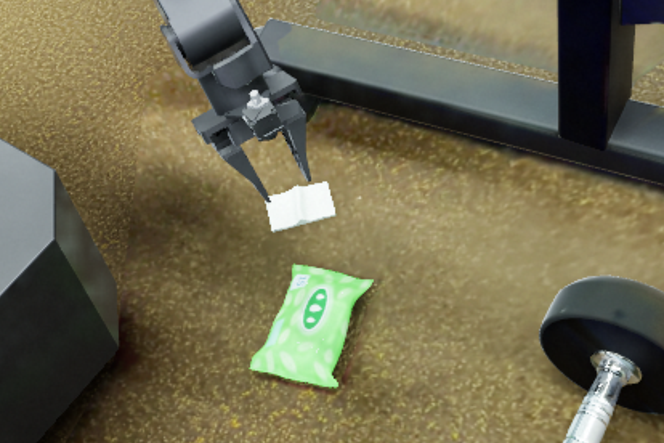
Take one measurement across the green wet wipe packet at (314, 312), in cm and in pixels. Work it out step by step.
True size ≈ 13.3 cm
Edge pixels: (292, 380), (329, 269)
Size in the image = sqrt((329 - 292)^2 + (380 - 269)^2) = 117 px
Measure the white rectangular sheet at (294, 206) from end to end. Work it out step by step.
True size ≈ 7.6 cm
Edge pixels: (267, 213), (330, 197)
Size in the image = sqrt((330 - 267)^2 + (213 - 197)^2) = 65 px
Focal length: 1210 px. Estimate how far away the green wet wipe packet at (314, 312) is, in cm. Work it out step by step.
Distance from the camera = focal length * true size / size in the image = 1210 * 13.3 / 117 = 137.5 cm
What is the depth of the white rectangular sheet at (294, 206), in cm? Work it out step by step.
Distance from the camera = focal length * true size / size in the image = 1210 * 7.6 / 65 = 141.5 cm
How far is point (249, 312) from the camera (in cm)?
134.7
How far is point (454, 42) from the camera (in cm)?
152.0
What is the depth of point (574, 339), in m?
1.128
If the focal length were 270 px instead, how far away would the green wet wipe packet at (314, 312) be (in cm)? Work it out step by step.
Distance from the camera = focal length * true size / size in the image = 270 * 13.3 / 117 = 30.7 cm
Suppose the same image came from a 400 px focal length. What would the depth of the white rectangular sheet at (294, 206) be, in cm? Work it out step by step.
Distance from the camera = focal length * true size / size in the image = 400 * 7.6 / 65 = 46.8 cm
